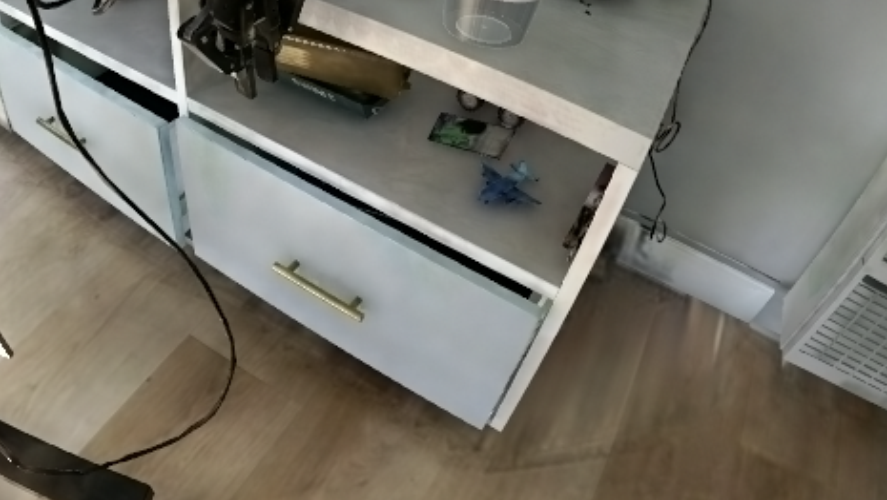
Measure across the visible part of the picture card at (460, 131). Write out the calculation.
True size ≈ 9.5 cm
Endpoints: (434, 124), (507, 145)
Size in pixels = √((507 - 434)² + (145 - 124)²) = 76 px
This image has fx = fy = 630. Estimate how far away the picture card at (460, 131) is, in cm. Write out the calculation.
Distance from the camera = focal length × true size / size in pixels = 630 × 9.5 / 76 = 78.8 cm
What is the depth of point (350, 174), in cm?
71.0
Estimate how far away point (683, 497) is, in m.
0.878
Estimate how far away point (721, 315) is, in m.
1.162
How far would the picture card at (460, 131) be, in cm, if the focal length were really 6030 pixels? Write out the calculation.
Distance from the camera = focal length × true size / size in pixels = 6030 × 9.5 / 76 = 753.8 cm
